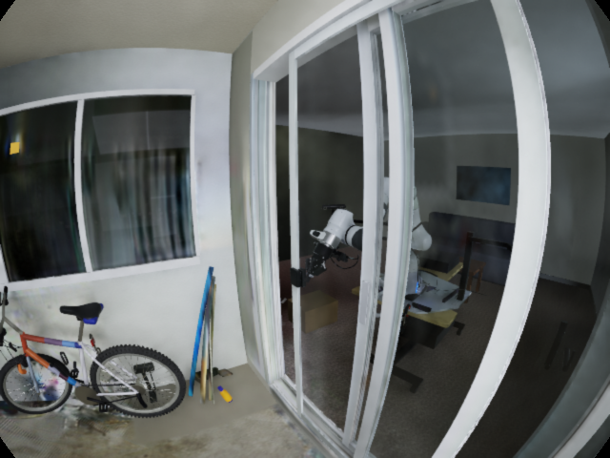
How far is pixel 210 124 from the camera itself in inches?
60.31

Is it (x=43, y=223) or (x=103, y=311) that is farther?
(x=103, y=311)

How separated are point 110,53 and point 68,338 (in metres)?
1.937

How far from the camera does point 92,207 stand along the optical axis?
3.896 feet

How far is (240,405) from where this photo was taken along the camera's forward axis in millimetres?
1471

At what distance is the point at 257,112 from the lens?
129.1 cm

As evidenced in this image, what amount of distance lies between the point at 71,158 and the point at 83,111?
0.308m

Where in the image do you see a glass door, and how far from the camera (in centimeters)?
(420, 83), 50.7 centimeters

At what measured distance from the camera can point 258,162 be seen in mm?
1337

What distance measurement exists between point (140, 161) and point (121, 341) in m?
1.245

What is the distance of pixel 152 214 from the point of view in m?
1.428

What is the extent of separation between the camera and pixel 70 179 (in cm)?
106.8

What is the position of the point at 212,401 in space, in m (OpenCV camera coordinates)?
(-0.682, 1.262, 1.483)

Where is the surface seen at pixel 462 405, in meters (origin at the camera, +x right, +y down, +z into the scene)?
(0.418, 0.468, 0.467)

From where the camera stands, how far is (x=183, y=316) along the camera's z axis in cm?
161.4

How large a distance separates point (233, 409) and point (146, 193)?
62.19 inches

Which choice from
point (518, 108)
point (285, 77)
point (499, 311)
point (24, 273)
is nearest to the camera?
point (518, 108)

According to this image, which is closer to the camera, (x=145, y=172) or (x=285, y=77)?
(x=145, y=172)
